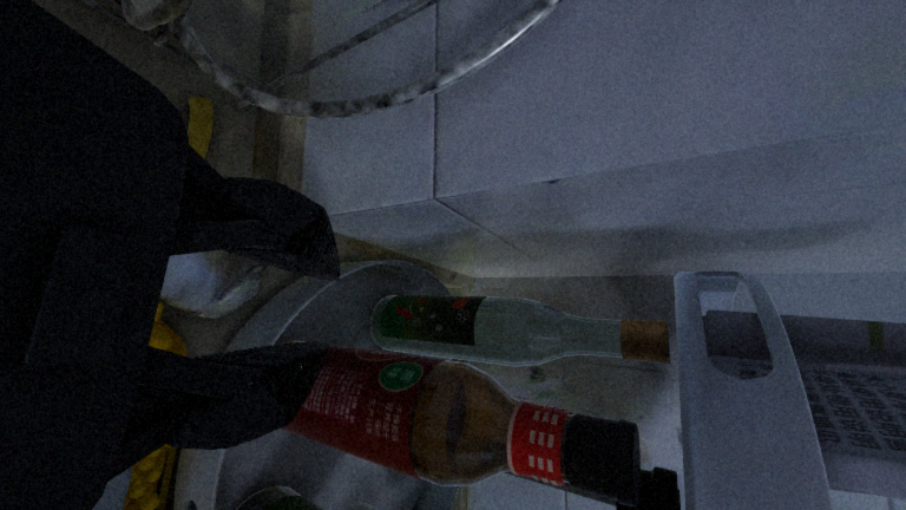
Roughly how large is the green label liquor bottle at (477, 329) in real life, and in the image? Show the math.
Physical size ≈ 21.7 cm
Endpoints: (370, 324), (620, 337)
Size in the image = √((620 − 370)² + (337 − 324)²) = 250 px
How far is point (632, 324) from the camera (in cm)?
24.2
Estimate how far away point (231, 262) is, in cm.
23.2
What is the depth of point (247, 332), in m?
0.24
